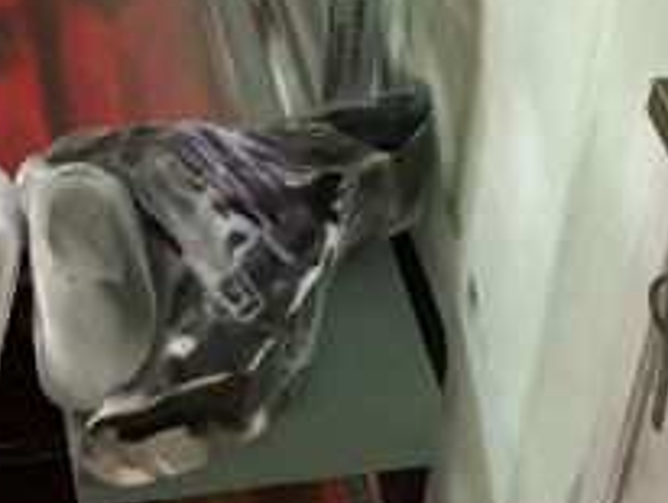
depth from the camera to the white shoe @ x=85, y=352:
155 cm
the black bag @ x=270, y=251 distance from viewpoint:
161 cm
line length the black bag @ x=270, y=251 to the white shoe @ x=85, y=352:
17 cm
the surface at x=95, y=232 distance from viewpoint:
161 cm
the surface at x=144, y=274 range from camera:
162 cm
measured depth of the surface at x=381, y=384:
166 cm
